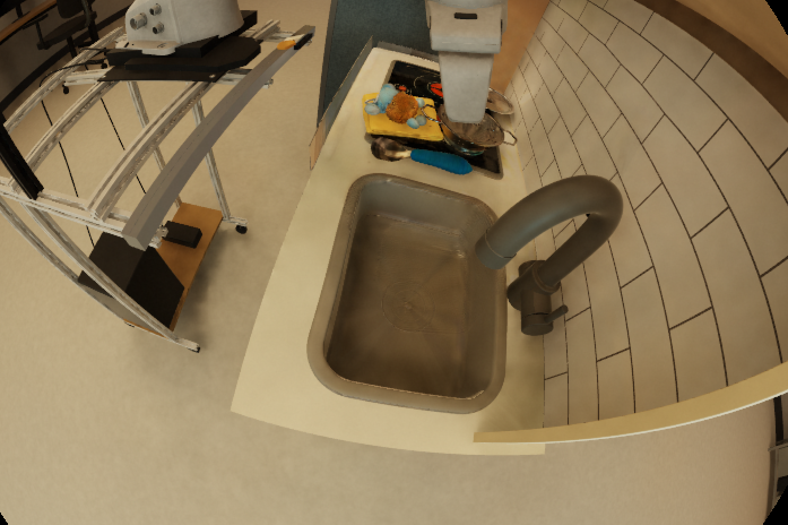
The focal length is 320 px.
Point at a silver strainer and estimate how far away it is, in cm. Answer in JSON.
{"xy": [467, 134], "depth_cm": 43.0}
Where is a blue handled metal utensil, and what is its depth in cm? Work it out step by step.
Pixel: (450, 163)
Opposite edges: (370, 146), (472, 168)
Size in the image = sqrt((472 - 370)^2 + (168 - 146)^2) = 104 px
Actual size ≈ 13.1 cm
Distance from the camera = focal length * actual size / size in the image = 320 * 13.1 / 104 = 40.3 cm
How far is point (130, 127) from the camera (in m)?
1.201
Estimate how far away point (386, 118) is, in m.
0.404
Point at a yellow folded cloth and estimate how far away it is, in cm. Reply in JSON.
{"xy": [379, 126], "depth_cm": 39.2}
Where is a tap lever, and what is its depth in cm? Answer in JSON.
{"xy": [540, 325], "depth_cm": 25.4}
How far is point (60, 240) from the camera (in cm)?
29.8
